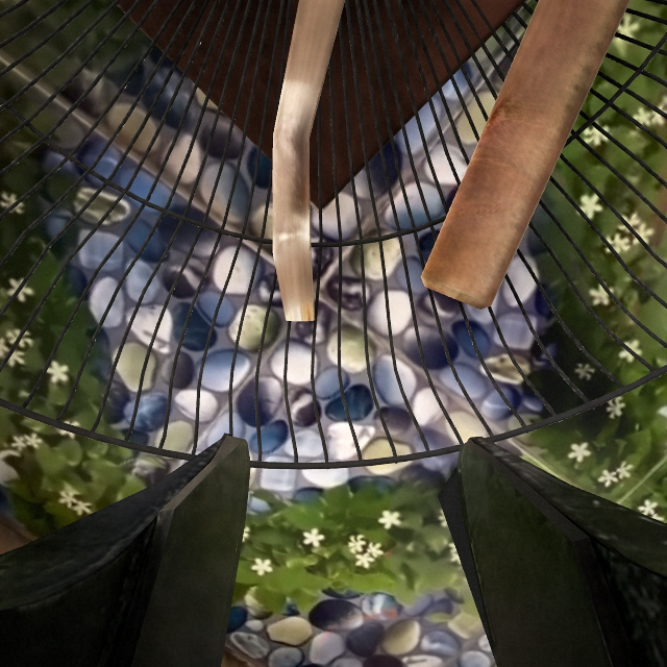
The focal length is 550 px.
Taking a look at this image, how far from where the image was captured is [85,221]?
489 mm

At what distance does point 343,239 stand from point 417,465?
0.246 meters

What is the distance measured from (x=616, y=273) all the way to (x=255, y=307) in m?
0.340

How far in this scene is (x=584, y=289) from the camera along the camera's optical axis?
1.698ft

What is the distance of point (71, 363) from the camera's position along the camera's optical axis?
0.529m

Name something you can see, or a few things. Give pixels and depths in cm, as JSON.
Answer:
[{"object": "wooden offcut", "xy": [588, 28], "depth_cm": 19.2}, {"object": "split firewood strip", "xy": [293, 130], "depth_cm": 20.2}, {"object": "black wire basket", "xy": [68, 157], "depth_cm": 22.7}]

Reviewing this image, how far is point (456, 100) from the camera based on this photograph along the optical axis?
0.467 meters

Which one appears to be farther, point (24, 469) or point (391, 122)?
point (24, 469)

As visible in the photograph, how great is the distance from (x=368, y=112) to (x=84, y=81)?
332mm

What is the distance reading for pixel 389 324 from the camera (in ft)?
0.776

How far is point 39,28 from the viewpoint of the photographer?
17.48 inches

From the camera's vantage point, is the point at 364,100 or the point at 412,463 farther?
the point at 412,463

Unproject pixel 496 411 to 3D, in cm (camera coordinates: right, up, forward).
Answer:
(16.4, -7.8, 55.2)

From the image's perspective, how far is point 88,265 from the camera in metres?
0.501

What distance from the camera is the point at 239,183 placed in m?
0.482

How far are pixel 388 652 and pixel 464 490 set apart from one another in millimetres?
622

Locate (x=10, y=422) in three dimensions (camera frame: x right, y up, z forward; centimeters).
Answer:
(-32.2, -8.9, 54.7)

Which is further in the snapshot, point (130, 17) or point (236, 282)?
point (236, 282)
